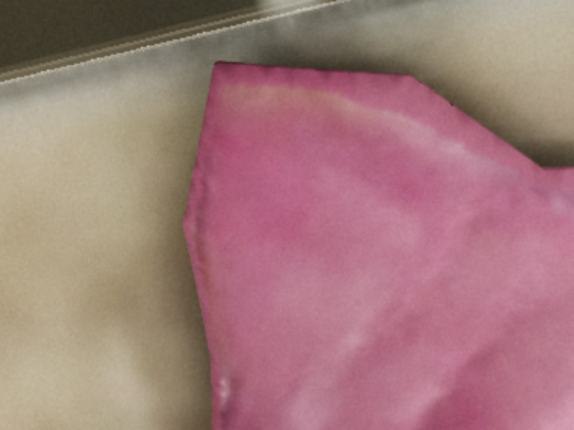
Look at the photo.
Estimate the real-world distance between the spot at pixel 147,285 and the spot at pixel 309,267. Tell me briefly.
Estimated: 1 inch.
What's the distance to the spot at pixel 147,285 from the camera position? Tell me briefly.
Somewhere near 7 inches.
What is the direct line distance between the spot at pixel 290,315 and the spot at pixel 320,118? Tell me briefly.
It's about 1 inch.
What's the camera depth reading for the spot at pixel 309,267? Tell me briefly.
That's 6 inches.
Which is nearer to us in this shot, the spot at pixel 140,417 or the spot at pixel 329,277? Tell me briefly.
The spot at pixel 329,277 is nearer the lens.
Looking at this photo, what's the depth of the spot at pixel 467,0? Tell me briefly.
Somewhere near 6 inches.
